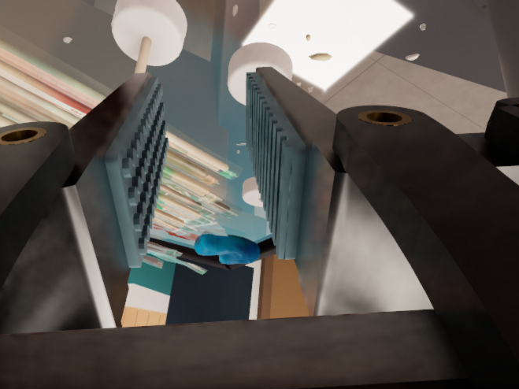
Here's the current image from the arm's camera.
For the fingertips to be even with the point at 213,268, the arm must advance 0.271 metres.
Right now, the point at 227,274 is 0.403 metres from the gripper tips.
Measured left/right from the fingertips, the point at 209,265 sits 0.001 metres right.
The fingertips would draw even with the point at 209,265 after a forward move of 0.271 metres.
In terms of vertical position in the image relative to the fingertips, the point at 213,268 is further down.
